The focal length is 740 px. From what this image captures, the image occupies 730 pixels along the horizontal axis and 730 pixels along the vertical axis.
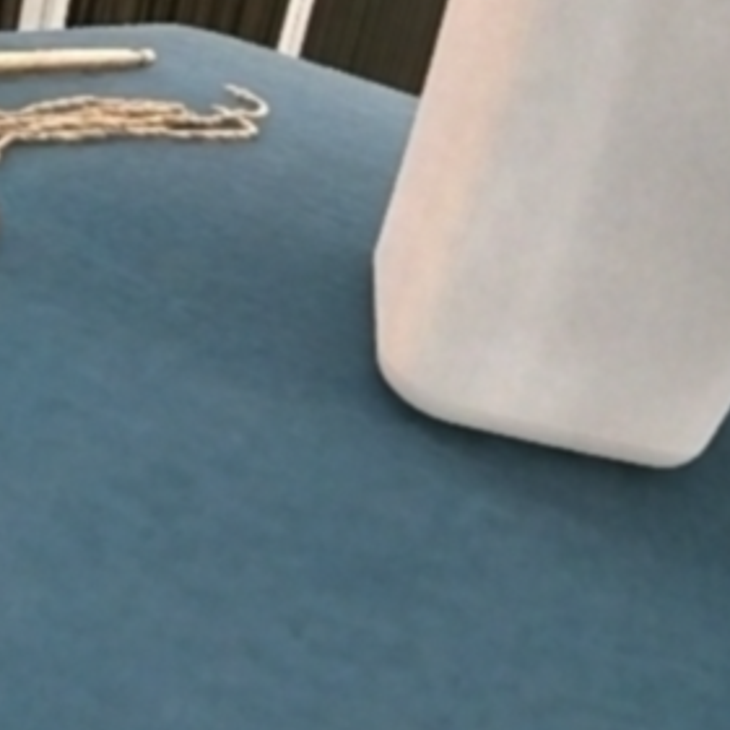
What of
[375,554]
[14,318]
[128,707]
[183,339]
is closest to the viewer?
[128,707]

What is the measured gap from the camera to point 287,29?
125.6 cm

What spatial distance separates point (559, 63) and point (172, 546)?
151mm

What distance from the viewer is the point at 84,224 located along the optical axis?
27.9 centimetres

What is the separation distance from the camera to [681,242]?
20.1 centimetres

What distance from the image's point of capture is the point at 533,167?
0.623 ft

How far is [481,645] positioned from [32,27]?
1056 mm

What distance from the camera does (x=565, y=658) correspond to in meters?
0.168

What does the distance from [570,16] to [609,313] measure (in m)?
0.086

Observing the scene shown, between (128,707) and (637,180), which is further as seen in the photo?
(637,180)

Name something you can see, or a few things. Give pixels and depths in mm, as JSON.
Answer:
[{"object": "white bin", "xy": [580, 219], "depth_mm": 197}, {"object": "light wooden stick", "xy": [6, 66], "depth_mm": 410}, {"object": "beige twisted rope", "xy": [180, 118], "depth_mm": 424}]

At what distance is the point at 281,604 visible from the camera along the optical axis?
0.519ft

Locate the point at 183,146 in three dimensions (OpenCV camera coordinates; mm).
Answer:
(-105, -125, 403)

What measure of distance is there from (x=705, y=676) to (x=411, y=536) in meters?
0.089

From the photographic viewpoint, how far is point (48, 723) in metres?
0.114

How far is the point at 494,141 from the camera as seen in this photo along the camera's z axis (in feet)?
0.630

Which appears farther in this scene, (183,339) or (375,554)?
(183,339)

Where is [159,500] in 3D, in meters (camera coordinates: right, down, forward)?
(-0.048, 0.034, 0.172)
